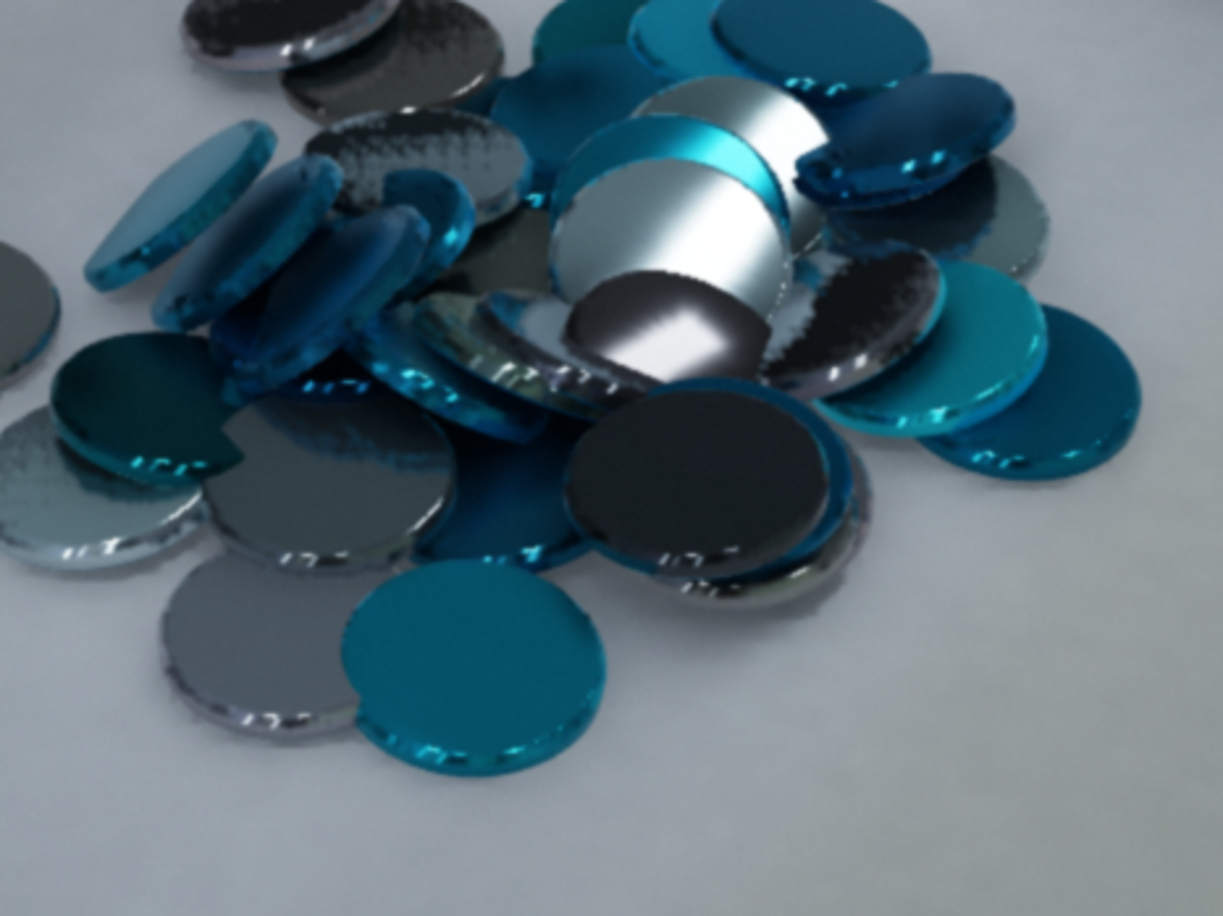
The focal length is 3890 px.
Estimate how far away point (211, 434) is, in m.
0.41
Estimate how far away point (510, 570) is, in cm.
40.2
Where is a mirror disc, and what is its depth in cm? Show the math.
Position in the image: (471, 675)
Edge pixels: (344, 667), (606, 667)
Size in the image = 606 − 344 = 262 px
Physical size ≈ 2.6 cm
Distance from the camera = focal length × physical size ÷ size in the image = 3890 × 2.6 ÷ 262 = 38.6 cm
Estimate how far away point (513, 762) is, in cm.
38.5
